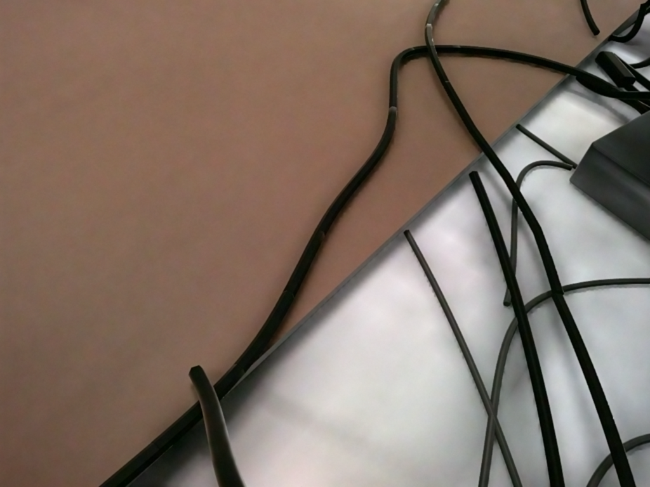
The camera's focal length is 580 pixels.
Operator: Pick the nearer of the point at (146,458) and the point at (87,170).
Robot: The point at (146,458)
Operator: Now determine: the point at (523,272) or the point at (311,54), which is farther from the camera?
Robot: The point at (311,54)
Operator: How far away from the viewer does the point at (401,227) sit?
Robot: 25.5 centimeters
Operator: Which object lies further away from the lens, the point at (236,250) or the point at (326,168)?
Robot: The point at (326,168)
